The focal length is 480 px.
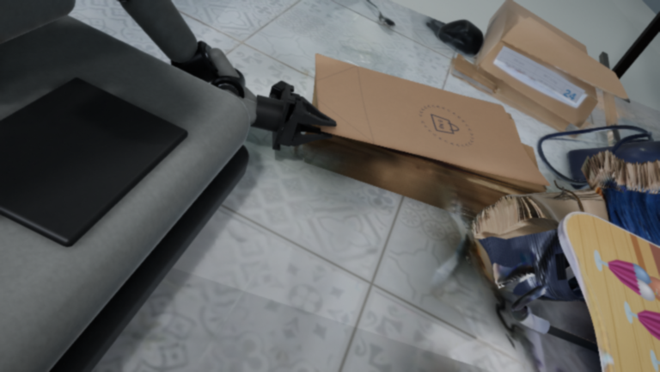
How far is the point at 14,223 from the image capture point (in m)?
0.417

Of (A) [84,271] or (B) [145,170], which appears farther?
(B) [145,170]

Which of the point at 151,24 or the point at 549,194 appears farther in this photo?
the point at 549,194

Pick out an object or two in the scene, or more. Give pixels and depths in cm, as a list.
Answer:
- brown cardboard box (567, 92): 132.2 cm
- brown paper bag (379, 98): 104.8 cm

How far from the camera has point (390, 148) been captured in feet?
3.042

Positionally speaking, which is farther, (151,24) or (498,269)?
(498,269)

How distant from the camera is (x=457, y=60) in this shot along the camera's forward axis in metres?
1.468

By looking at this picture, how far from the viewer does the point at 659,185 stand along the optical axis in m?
0.772

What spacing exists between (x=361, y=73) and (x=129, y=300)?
75.8 centimetres

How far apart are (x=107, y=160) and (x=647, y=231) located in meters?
0.773

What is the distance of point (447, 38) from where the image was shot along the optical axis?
159.3 centimetres

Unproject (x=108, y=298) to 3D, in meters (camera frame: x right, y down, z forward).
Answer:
(-0.206, 0.104, 0.451)

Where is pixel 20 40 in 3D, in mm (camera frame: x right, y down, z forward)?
(-377, -177, 591)

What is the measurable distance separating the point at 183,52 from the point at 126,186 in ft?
1.062

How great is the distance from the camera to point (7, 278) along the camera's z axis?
0.382m

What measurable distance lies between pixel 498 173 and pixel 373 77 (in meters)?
0.354

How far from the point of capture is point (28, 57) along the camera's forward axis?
0.574 metres

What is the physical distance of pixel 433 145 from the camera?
970 millimetres
